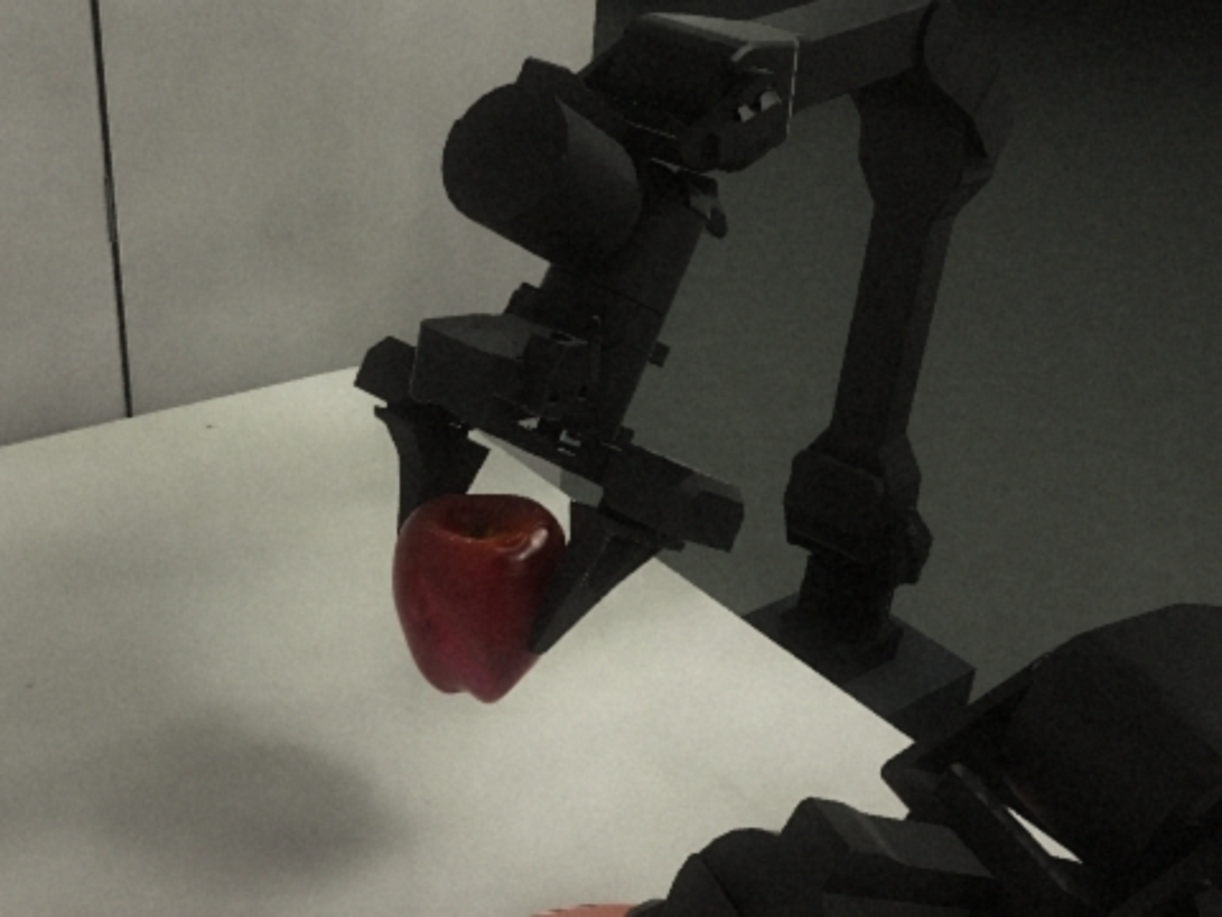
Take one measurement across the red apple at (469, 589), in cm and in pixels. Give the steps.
Physical span: about 9.0 cm
Endpoints: (446, 692), (492, 494)
Span in pixels = sqrt((492 - 446)^2 + (692 - 494)^2) = 203 px
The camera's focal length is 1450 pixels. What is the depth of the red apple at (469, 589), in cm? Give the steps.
Distance = focal length * physical span / span in pixels = 1450 * 9.0 / 203 = 64.3 cm
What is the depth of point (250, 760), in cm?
70.1
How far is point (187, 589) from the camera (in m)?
0.820
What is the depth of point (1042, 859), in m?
0.351
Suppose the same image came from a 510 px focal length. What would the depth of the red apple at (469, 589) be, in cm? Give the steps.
Distance = focal length * physical span / span in pixels = 510 * 9.0 / 203 = 22.6 cm
